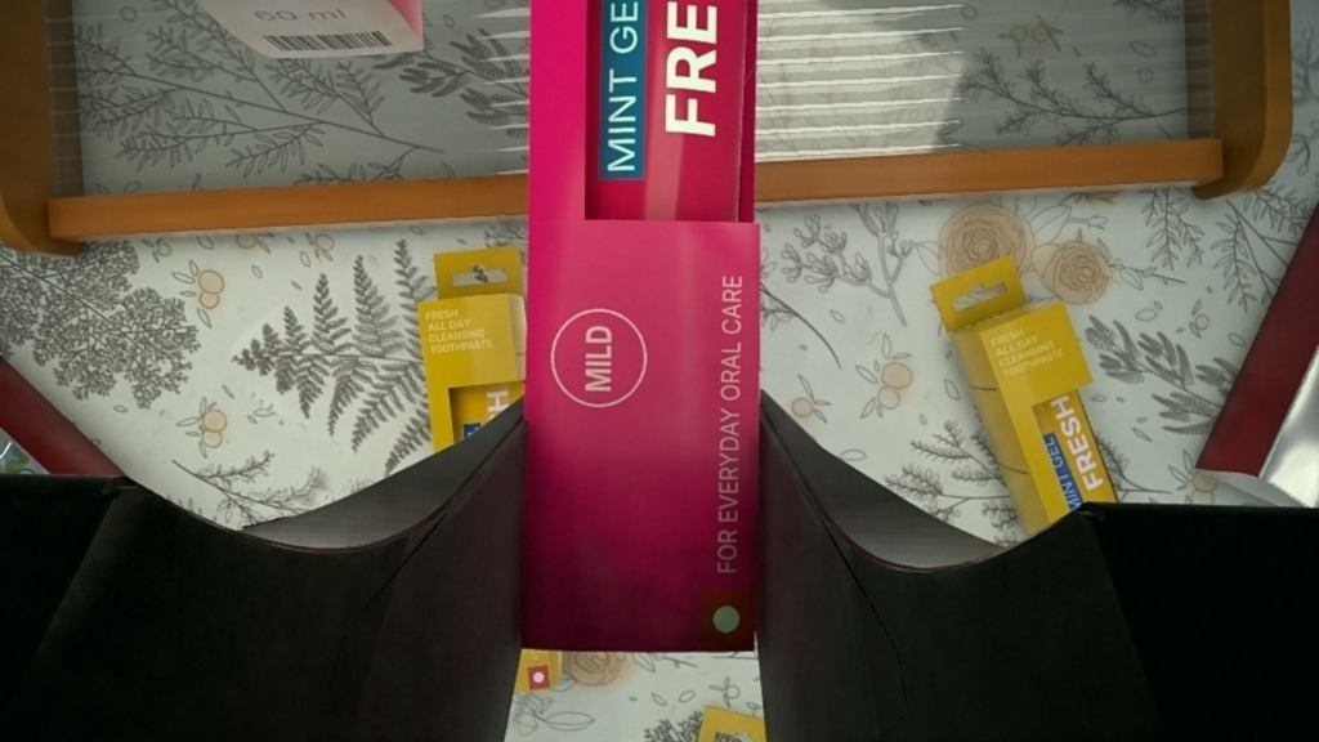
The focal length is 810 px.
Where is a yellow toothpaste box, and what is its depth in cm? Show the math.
Pixel: (1063, 460)
Edge pixels: (977, 411), (1088, 369)
Span in the image = √((1088 - 977)² + (411 - 369)²) = 119 px
True span ≈ 4.6 cm
Depth = focal length × true span / span in the image = 810 × 4.6 / 119 = 31.3 cm
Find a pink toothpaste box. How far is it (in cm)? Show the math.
Pixel: (615, 437)
Edge pixels: (526, 323), (759, 327)
Span in the image = √((759 - 526)² + (327 - 323)²) = 233 px
True span ≈ 3.5 cm
Depth = focal length × true span / span in the image = 810 × 3.5 / 233 = 12.2 cm
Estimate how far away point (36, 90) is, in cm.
32.2
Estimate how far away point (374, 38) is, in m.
0.173
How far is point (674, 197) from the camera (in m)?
0.128
